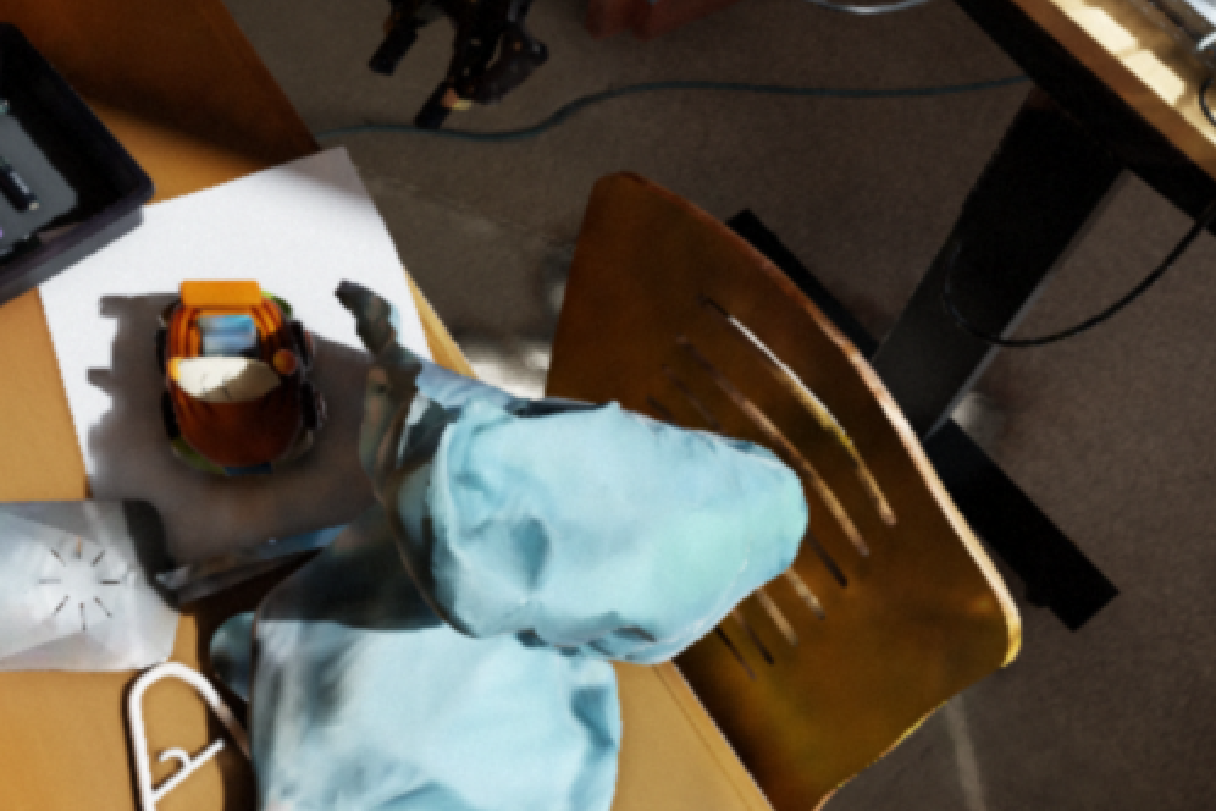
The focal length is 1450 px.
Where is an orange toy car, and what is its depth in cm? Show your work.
Pixel: (242, 387)
Edges: (229, 281), (249, 473)
Apparent size = sqrt((249 - 229)^2 + (473 - 281)^2) = 193 px
Real size ≈ 11.5 cm
Depth = focal length * real size / apparent size = 1450 * 11.5 / 193 = 86.4 cm
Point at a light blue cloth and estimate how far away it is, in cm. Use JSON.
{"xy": [440, 743], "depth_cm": 75.1}
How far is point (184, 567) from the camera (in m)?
0.81
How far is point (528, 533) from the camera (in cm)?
69.2
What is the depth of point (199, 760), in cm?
77.0
